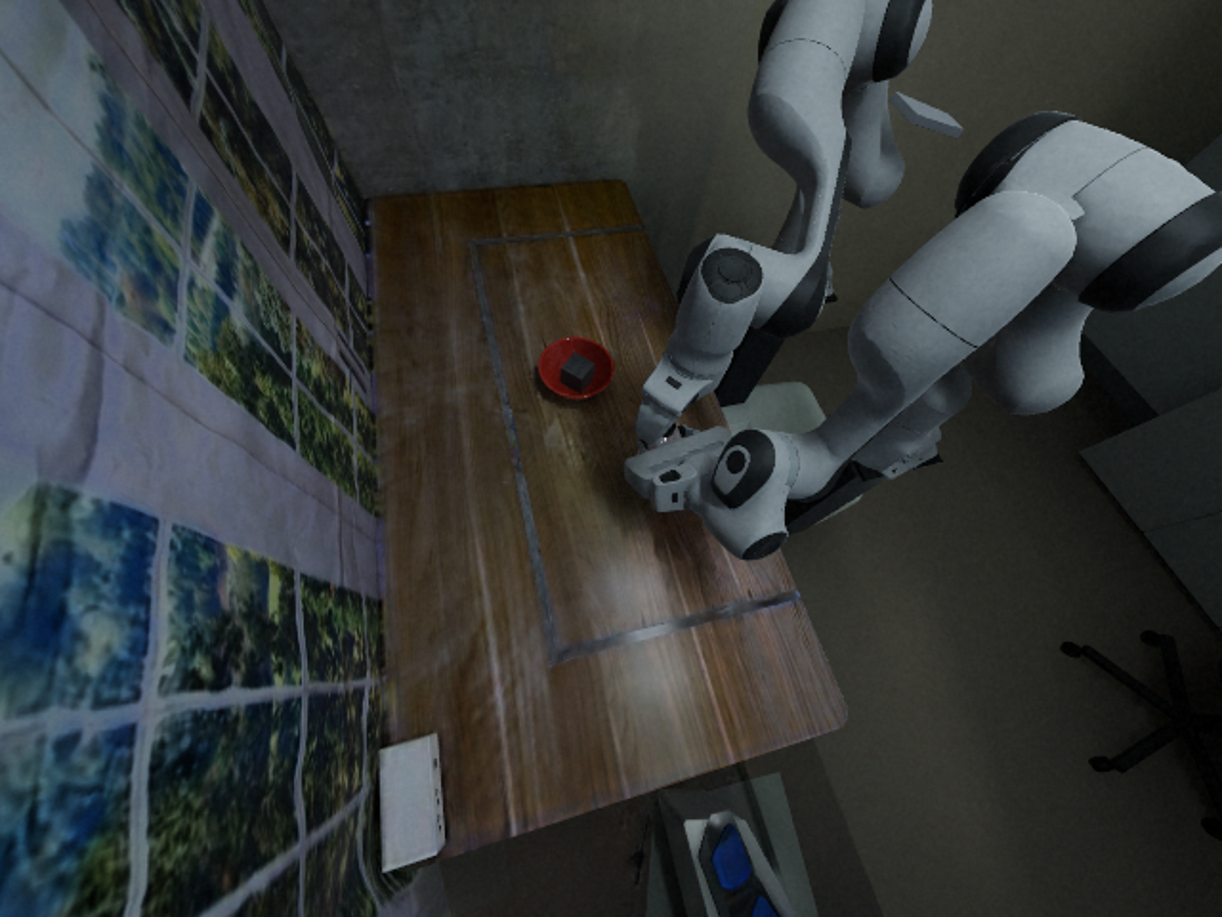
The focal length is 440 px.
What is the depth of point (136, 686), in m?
0.28
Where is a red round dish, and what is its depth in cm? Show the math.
Position in the image: (548, 360)
Edges: (538, 367), (614, 367)
Apparent span = 614 - 538 = 76 px
True span ≈ 16.5 cm
Depth = focal length * true span / apparent span = 440 * 16.5 / 76 = 95.5 cm
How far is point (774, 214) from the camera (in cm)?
161.8
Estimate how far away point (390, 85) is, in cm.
102.8
